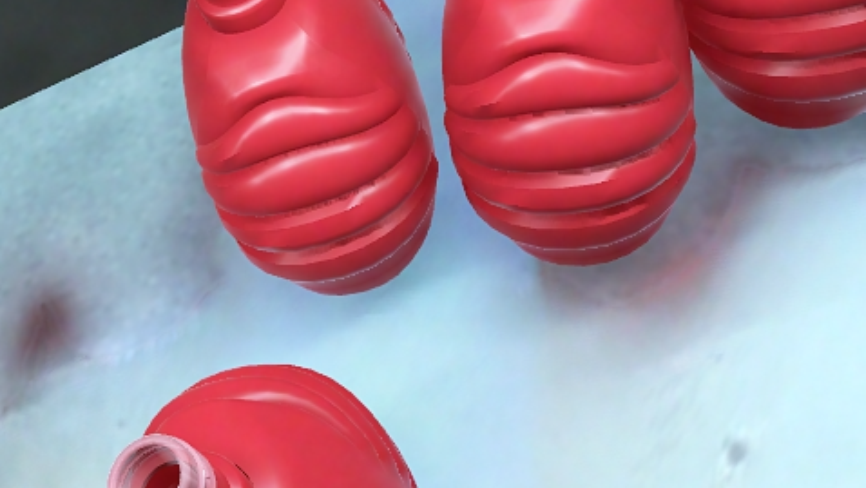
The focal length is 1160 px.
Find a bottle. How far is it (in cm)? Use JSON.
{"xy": [345, 173], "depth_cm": 38.7}
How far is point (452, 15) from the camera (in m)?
0.386
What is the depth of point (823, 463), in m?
0.376
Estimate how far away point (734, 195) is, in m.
0.435
